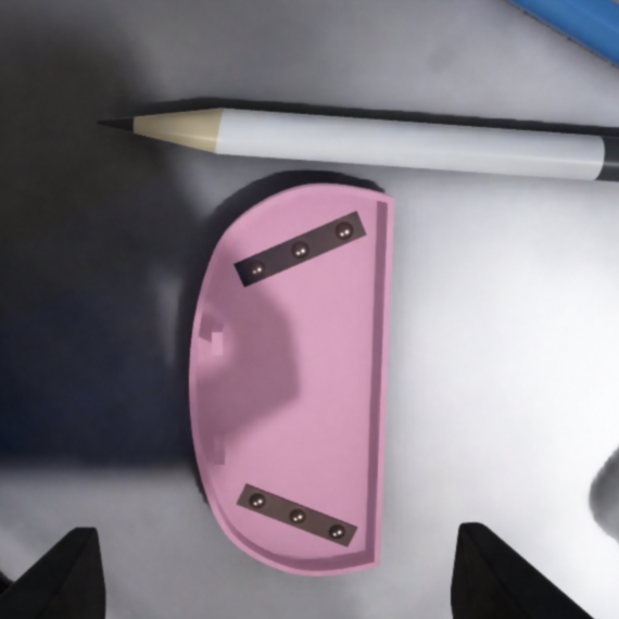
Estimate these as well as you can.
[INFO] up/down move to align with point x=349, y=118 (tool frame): up 4.7 cm
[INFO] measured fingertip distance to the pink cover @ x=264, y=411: 3.9 cm
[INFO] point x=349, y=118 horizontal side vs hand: right
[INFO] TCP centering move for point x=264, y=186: left 0.2 cm, then up 3.5 cm
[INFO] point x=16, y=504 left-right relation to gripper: left
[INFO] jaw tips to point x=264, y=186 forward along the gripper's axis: 5.0 cm
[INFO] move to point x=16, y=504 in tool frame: left 4.8 cm, then down 2.1 cm, then forward 3.7 cm
